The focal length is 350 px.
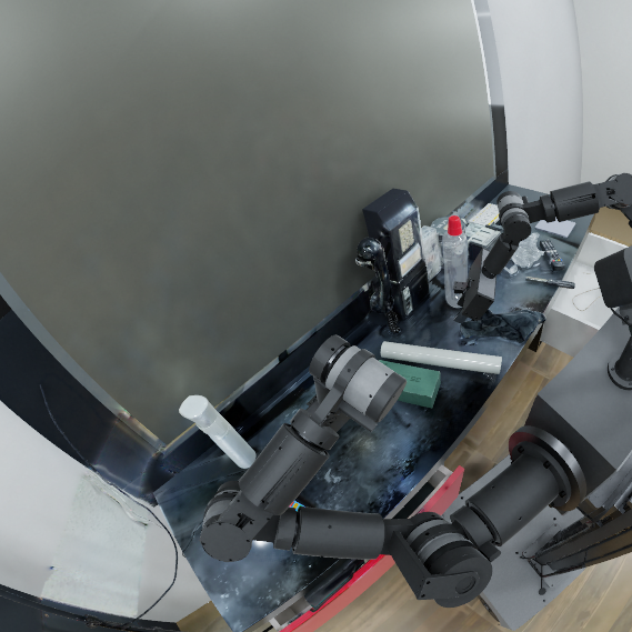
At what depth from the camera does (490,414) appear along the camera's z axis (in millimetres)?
1604

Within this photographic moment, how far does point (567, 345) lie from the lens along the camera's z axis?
0.993 m

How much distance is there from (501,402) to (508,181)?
1.127m

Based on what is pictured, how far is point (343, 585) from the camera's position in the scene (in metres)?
0.578

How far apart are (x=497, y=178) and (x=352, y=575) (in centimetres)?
153.3

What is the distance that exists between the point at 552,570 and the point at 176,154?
5.163ft

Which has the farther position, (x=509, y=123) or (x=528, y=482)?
(x=509, y=123)

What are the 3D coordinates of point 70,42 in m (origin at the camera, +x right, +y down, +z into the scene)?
(-0.383, -0.421, 0.320)

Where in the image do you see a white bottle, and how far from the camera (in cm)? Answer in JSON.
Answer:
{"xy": [230, 444], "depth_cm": 71.5}

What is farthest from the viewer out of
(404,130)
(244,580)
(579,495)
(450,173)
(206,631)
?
(206,631)

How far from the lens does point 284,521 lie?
407 mm

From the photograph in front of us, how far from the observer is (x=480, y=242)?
104.3 cm

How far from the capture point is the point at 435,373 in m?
0.773

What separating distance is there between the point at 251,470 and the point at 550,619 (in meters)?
1.548

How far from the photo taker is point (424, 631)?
3.146 ft

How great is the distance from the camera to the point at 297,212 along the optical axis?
0.742 m

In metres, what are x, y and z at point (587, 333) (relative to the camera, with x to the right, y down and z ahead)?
(0.887, 0.065, 0.893)

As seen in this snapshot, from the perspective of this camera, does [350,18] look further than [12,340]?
Yes
